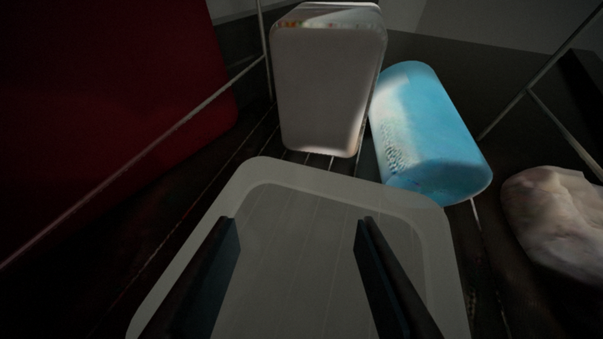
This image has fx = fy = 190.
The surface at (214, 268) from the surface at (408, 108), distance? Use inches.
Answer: 7.2
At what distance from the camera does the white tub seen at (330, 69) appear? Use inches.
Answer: 5.9
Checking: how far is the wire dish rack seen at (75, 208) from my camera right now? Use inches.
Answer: 4.5
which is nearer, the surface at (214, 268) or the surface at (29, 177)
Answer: surface at (214, 268)
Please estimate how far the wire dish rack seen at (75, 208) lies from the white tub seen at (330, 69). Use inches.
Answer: 7.7
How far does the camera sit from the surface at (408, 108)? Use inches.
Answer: 6.5
